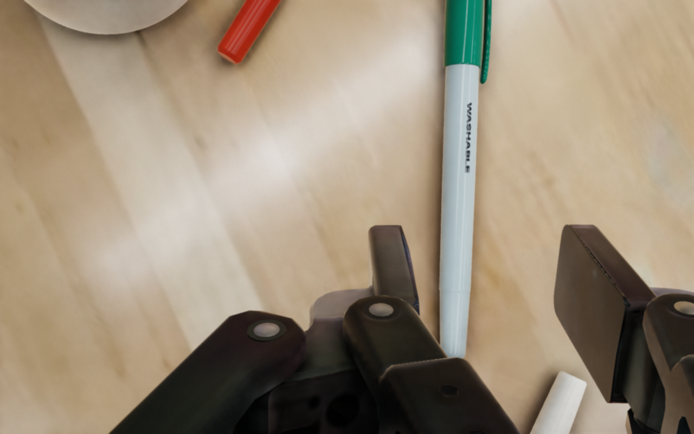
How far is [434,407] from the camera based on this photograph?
0.294 ft

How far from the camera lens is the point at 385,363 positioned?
0.348 ft

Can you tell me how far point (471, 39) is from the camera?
0.234 meters

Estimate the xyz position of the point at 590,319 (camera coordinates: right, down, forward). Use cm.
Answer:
(4.7, 2.0, 14.6)

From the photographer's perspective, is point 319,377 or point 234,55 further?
point 234,55

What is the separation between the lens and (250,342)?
0.369ft

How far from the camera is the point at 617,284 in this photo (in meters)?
0.136

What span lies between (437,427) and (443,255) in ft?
0.499

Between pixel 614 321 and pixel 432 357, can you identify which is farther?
pixel 614 321

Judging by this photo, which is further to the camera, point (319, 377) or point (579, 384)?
point (579, 384)

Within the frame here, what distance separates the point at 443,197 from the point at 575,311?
3.47 inches

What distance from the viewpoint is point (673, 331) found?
0.115 metres

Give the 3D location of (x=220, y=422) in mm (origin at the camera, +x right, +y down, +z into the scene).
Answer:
(-16, 26, 97)

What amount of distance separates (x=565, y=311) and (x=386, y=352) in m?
0.067

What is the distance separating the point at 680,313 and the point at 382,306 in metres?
0.048

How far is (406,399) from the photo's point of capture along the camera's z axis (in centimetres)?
9.2

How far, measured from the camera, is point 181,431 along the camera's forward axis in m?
0.092

